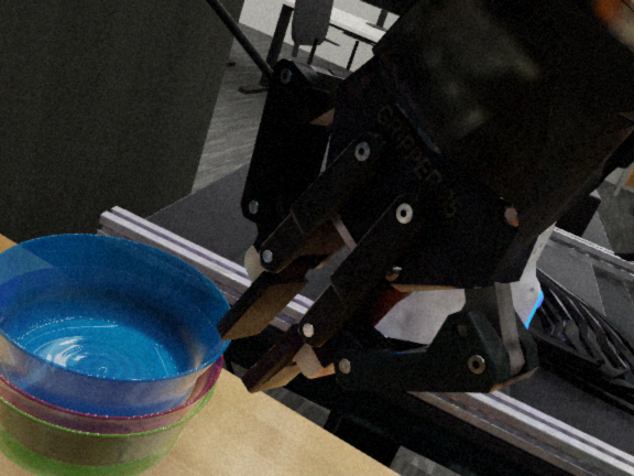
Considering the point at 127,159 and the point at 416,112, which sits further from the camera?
the point at 127,159

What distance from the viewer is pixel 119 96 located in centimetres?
163.6

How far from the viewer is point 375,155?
205 millimetres

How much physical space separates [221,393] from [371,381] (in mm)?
227

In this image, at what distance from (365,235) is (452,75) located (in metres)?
0.060

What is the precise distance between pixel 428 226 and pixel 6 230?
1.484m

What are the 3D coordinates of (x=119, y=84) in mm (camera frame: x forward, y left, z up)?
(1615, 468, 364)

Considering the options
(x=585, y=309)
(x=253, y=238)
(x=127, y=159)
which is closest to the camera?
(x=253, y=238)

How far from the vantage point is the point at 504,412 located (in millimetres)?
526

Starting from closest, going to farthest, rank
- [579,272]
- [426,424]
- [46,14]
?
[426,424], [579,272], [46,14]

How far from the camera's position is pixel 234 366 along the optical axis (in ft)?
6.861

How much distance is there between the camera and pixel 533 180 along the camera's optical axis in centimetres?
17.3

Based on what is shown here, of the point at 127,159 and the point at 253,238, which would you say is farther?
the point at 127,159

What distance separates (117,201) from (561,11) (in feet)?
5.857

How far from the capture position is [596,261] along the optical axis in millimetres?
1044

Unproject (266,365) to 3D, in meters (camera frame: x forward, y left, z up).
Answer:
(0.248, 0.018, -0.046)

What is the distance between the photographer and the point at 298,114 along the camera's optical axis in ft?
0.762

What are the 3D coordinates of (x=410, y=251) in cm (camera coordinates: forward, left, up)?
(20.6, -2.8, -0.4)

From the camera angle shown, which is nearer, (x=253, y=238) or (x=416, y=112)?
(x=416, y=112)

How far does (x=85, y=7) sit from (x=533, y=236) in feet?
4.620

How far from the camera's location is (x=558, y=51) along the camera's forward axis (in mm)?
152

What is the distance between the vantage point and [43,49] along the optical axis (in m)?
1.355

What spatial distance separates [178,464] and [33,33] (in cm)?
118.5
